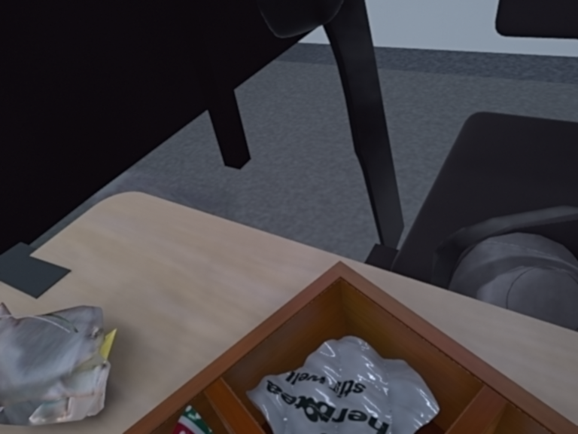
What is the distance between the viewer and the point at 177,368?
184 mm

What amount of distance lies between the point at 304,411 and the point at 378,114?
41.9cm

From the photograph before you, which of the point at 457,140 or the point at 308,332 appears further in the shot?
the point at 457,140

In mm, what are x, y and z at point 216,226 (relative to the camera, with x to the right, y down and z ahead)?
(-46, 6, 255)

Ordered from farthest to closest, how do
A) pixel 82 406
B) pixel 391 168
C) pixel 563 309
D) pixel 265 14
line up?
pixel 391 168, pixel 265 14, pixel 563 309, pixel 82 406

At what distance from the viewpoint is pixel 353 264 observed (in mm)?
215

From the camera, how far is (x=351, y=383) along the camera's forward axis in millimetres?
129

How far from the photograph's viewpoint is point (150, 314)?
21.0 centimetres

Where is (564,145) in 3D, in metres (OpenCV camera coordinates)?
(0.423, -0.109, 0.617)

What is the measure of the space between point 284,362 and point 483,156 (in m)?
0.587

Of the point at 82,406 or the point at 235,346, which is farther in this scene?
the point at 82,406

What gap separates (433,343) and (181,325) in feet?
0.417

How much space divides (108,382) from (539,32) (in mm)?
786

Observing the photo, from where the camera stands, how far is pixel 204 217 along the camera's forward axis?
263 mm

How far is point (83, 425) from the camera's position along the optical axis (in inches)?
6.72

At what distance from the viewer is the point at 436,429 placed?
14.7cm

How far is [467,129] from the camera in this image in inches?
27.27

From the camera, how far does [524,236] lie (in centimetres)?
26.7

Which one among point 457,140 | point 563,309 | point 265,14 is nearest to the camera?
point 563,309

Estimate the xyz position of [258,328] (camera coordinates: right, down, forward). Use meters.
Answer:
(-0.010, 0.037, 0.135)

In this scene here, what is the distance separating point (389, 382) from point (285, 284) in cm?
9.2

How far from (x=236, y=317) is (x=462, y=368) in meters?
0.114

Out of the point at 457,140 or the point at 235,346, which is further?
the point at 457,140
